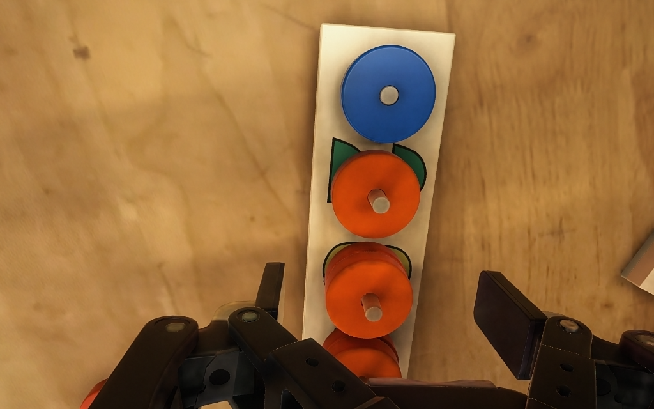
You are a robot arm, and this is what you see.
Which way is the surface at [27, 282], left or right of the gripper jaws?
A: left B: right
A
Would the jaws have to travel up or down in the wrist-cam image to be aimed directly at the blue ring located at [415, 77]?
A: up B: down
A
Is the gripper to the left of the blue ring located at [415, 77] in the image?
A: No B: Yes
B
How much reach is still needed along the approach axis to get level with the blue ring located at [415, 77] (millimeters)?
9 mm
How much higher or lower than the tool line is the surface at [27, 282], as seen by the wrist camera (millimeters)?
down: 14 mm
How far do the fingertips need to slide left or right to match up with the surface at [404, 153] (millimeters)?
right: 14 mm
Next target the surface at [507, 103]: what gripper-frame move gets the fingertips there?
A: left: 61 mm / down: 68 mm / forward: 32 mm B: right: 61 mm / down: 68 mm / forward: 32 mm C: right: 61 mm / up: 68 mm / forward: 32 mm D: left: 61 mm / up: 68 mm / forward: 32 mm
C
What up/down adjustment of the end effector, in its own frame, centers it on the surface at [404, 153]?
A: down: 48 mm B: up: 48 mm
B
